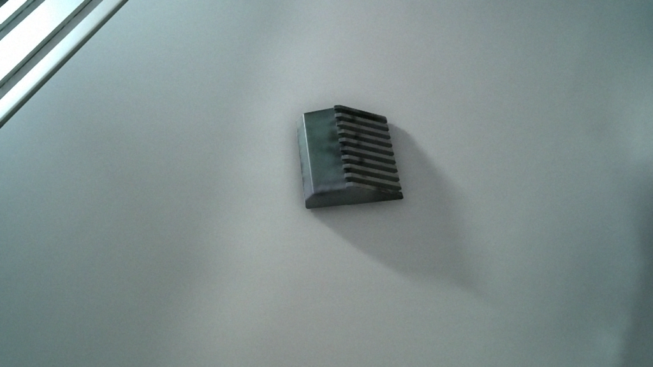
nearer of the surface at (x=138, y=342) and the surface at (x=529, y=134):
surface at (x=138, y=342)
nearer of the surface at (x=564, y=32) and the surface at (x=419, y=320):
surface at (x=419, y=320)
Distance (the surface at (x=111, y=254), the dark ridged block seen at (x=344, y=147)) (inches):
4.4
estimated depth of the surface at (x=111, y=254) (inches):
11.8
the dark ridged block seen at (x=344, y=147) depth (from camera) (inches):
12.2
the surface at (x=189, y=223) distance from lens (inches):
12.1
spatial distance the surface at (x=138, y=342) to the surface at (x=529, y=134) (inches):
7.8
